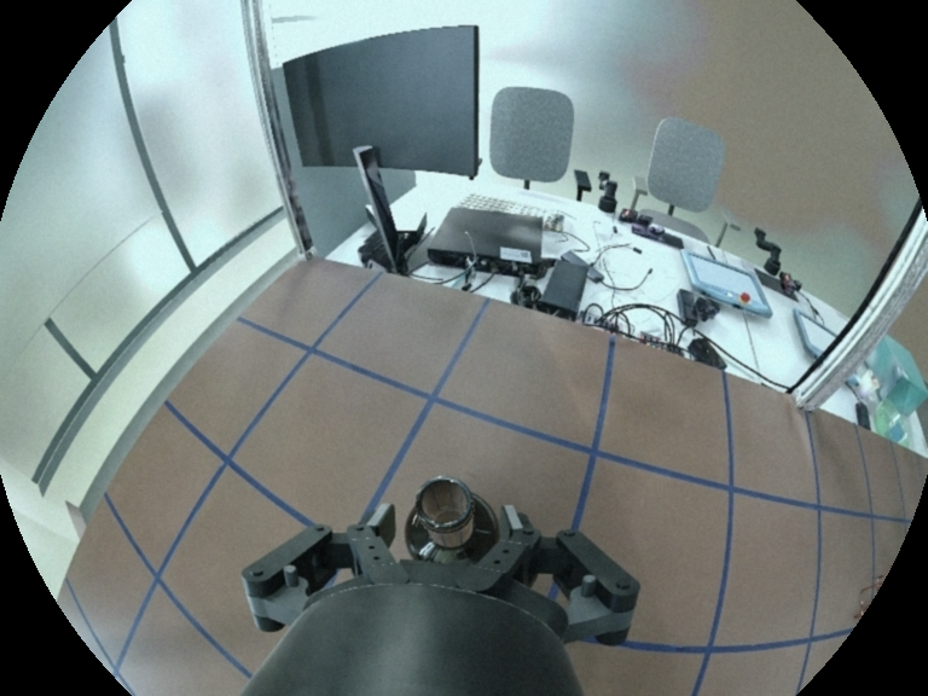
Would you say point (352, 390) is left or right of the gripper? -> left
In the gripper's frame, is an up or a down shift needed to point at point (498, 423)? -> up
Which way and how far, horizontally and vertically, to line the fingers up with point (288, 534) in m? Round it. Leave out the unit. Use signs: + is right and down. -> [-0.21, 0.12]
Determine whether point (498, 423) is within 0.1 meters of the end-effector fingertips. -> No.
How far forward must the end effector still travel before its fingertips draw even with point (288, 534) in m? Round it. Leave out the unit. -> 0.17
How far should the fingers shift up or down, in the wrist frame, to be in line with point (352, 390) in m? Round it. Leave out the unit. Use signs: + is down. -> -0.07
